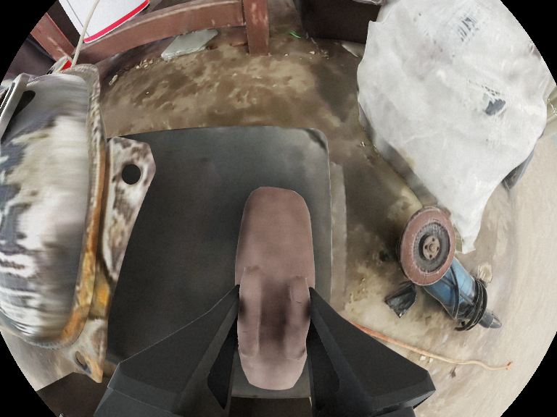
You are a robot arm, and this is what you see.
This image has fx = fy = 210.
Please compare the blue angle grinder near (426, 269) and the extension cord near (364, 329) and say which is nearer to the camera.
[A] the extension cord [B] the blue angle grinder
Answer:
B
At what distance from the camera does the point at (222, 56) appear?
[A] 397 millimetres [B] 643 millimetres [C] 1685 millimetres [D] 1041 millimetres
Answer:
A
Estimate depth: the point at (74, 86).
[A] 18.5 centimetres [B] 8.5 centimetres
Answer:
B
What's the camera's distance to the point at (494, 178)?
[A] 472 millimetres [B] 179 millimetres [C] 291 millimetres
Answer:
B
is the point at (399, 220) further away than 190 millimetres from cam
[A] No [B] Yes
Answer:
B
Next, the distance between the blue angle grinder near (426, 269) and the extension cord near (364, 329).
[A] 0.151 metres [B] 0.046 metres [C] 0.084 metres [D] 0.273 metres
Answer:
A
